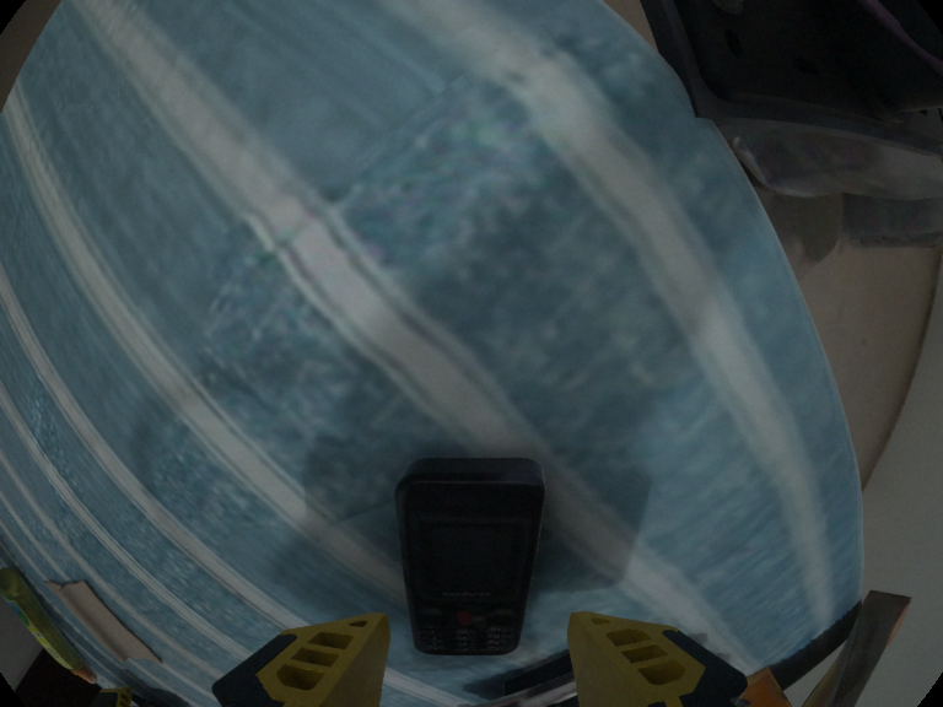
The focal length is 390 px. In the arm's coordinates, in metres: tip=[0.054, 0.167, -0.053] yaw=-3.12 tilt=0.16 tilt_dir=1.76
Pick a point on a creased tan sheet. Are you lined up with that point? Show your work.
Creased tan sheet: pixel (146, 652)
Where the gripper would land: (477, 608)
Gap right in the image: about -0.274 m
Gap up in the image: about -0.165 m
Image right, in the arm's axes = (cos(yaw), sin(yaw)) = (cos(-3.12), sin(-3.12)) = (-1.000, -0.022)
Image up, in the arm's axes = (-sin(yaw), cos(yaw)) = (0.022, -1.000)
Move = gap right * image right + gap up * image up = -0.274 * (-1.000, -0.022) + (-0.165) * (0.022, -1.000) = (0.270, 0.171) m
Goal = tip + move = (0.054, 0.167) + (0.270, 0.171) = (0.324, 0.338) m
Length of the move = sqrt(0.270^2 + 0.171^2) = 0.320 m
Lined up (within 0.02 m)? 0.320 >= 0.02, so no
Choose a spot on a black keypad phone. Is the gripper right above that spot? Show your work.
Black keypad phone: pixel (474, 566)
Where the gripper would land: (477, 608)
Gap right in the image: about -0.001 m
Gap up in the image: about 0.024 m
Image right, in the arm's axes = (cos(yaw), sin(yaw)) = (cos(-3.12), sin(-3.12)) = (-1.000, -0.022)
Image up, in the arm's axes = (-sin(yaw), cos(yaw)) = (0.022, -1.000)
Move = gap right * image right + gap up * image up = -0.001 * (-1.000, -0.022) + 0.024 * (0.022, -1.000) = (0.002, -0.024) m
Goal = tip + move = (0.054, 0.167) + (0.002, -0.024) = (0.056, 0.143) m
Length of the move = sqrt(0.002^2 + (-0.024)^2) = 0.024 m
Lined up (within 0.02 m)? 0.024 >= 0.02, so no
